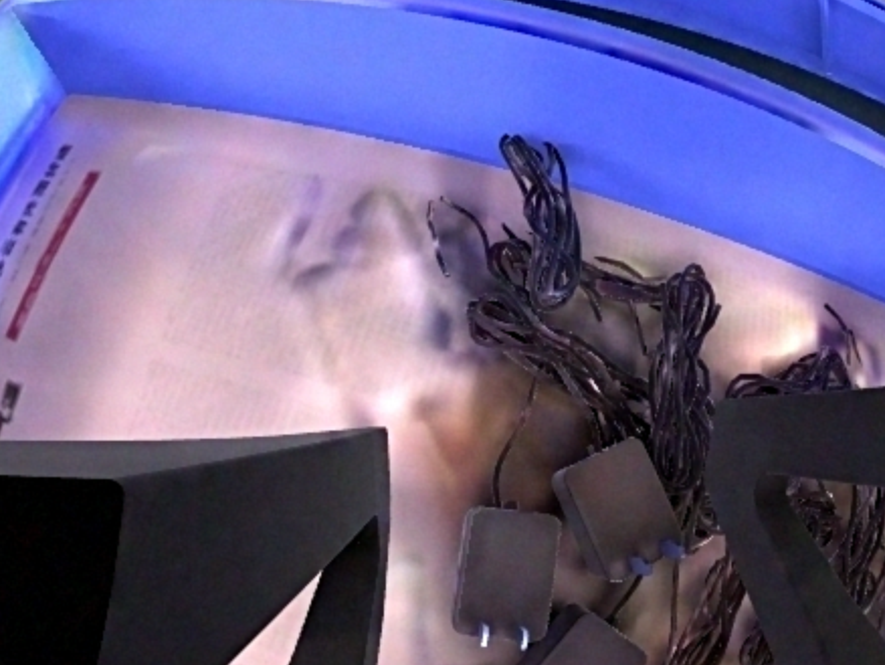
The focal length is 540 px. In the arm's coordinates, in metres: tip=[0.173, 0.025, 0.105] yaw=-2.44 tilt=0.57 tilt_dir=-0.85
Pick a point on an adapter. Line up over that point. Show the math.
Adapter: at (512, 585)
Going straight down, the gripper lands at: (487, 497)
Gap right in the picture ≈ 0.007 m
Gap up in the picture ≈ -0.032 m
Picture right, in the arm's axes = (cos(yaw), sin(yaw)) = (cos(-2.44), sin(-2.44)) = (-0.764, -0.645)
Picture up, in the arm's axes = (-sin(yaw), cos(yaw)) = (0.645, -0.764)
Move = gap right · picture right + gap up · picture up = 0.007 · (-0.764, -0.645) + (-0.032) · (0.645, -0.764) = (-0.026, 0.020) m
Target = tip + move = (0.173, 0.025) + (-0.026, 0.020) = (0.147, 0.045) m
Distance to move = √((-0.026)² + 0.020²) = 0.033 m
Lined up already (within 0.02 m)? 0.033 ≥ 0.02, so no
